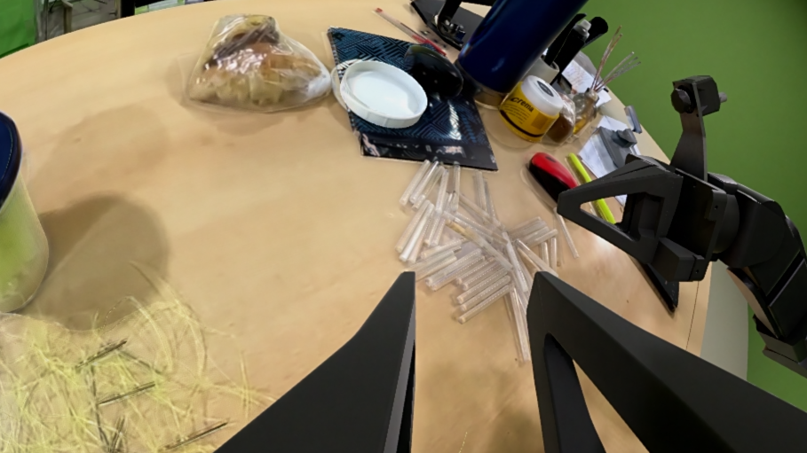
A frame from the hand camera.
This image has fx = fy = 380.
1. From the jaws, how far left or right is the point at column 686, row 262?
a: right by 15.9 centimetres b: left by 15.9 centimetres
a
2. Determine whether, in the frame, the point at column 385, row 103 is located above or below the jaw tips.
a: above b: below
a
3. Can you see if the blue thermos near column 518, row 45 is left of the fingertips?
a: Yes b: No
b
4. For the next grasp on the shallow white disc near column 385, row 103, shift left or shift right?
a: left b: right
a
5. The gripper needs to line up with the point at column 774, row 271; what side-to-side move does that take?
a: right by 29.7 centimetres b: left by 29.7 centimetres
a
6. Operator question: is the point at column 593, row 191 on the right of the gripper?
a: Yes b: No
a
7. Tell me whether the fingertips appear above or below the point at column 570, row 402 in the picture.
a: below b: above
b
